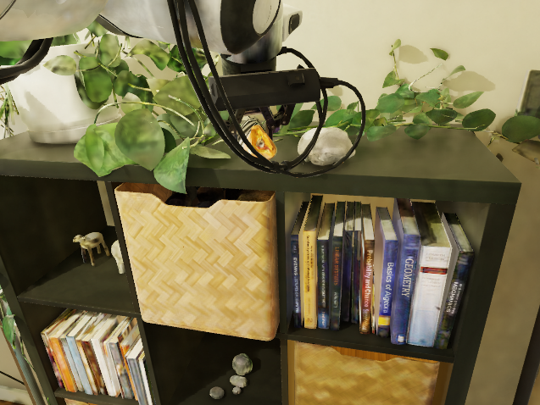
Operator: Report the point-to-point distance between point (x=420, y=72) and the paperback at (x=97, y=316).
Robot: approximately 42.7 inches
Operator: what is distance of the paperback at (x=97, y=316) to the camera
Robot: approximately 43.0 inches
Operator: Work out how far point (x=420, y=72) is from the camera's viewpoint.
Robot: approximately 36.1 inches
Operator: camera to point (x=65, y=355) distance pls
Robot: approximately 42.0 inches
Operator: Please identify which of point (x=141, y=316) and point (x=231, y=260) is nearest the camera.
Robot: point (x=231, y=260)
